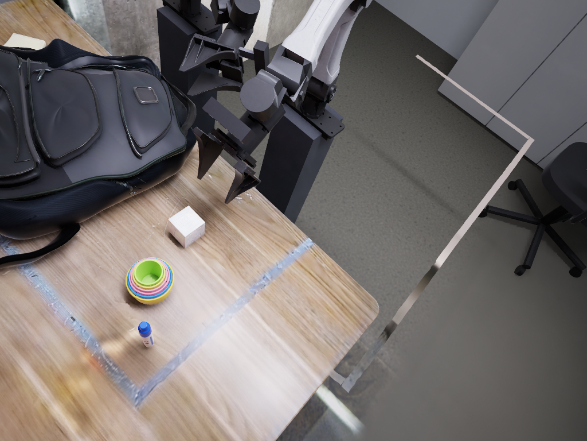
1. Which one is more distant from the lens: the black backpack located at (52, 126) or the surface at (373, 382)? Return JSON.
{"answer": "surface at (373, 382)"}
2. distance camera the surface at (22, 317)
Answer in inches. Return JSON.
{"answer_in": 27.3}
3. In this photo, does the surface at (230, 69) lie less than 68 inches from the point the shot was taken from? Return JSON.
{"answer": true}
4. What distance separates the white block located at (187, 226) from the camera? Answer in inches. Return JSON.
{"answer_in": 31.3}
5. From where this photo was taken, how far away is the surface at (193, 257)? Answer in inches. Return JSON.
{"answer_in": 32.3}
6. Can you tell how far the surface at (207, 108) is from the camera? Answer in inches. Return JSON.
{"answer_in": 25.3}
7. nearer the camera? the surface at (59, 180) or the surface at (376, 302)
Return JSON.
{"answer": "surface at (59, 180)"}
